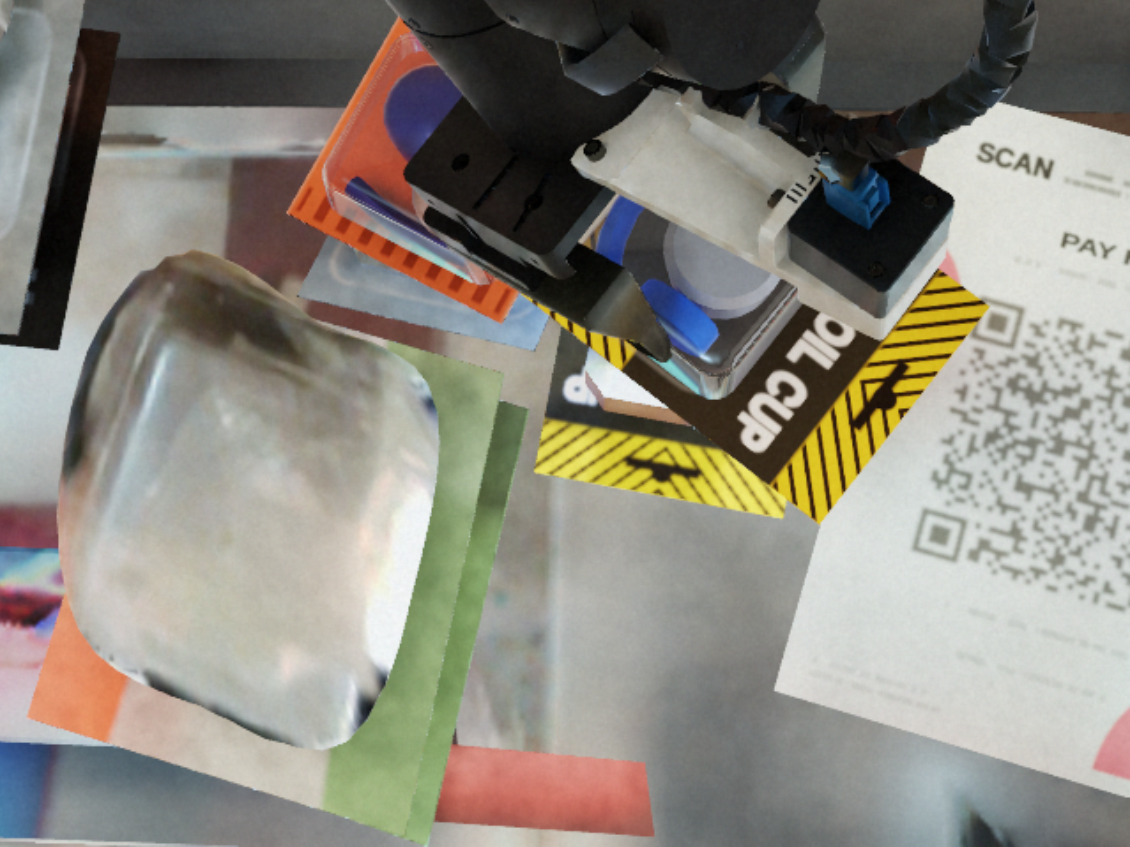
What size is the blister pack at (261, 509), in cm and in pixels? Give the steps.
Real size ≈ 15.0 cm
Edge pixels: (205, 774), (304, 313)
Apparent size = √((304 − 205)² + (774 − 313)²) = 472 px
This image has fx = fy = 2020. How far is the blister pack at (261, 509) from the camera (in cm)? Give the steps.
Distance = focal length × real size / apparent size = 2020 × 15.0 / 472 = 64.2 cm
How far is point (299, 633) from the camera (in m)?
0.59
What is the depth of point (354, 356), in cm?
61.0
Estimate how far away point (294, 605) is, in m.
0.60
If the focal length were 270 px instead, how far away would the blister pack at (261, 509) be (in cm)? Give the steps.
Distance = focal length × real size / apparent size = 270 × 15.0 / 472 = 8.6 cm
